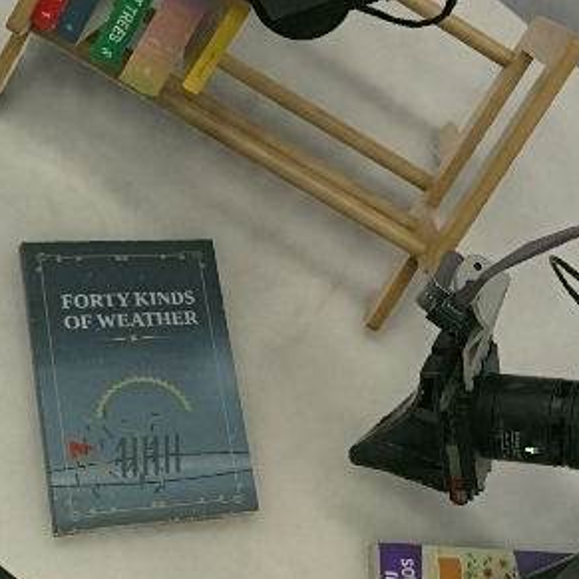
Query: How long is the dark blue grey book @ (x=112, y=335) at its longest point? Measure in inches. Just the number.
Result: 8.3
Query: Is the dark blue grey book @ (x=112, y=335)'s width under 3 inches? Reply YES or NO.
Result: NO
